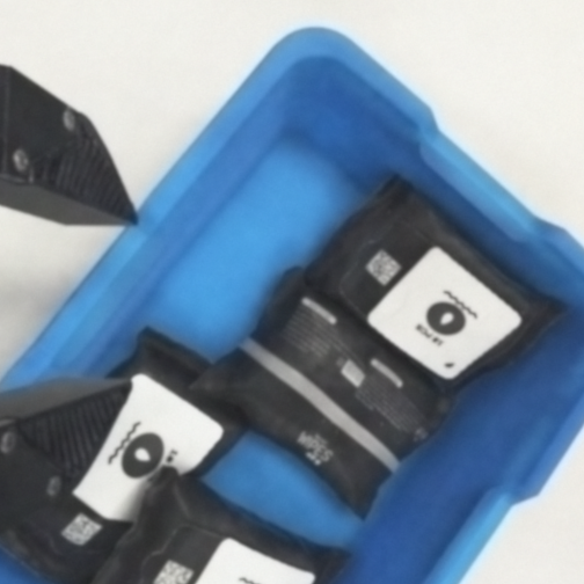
camera depth of the black package at (232, 560): 0.28 m
direct distance the black package at (232, 560)–point (481, 23): 0.34 m
depth reading for point (546, 153): 0.36 m
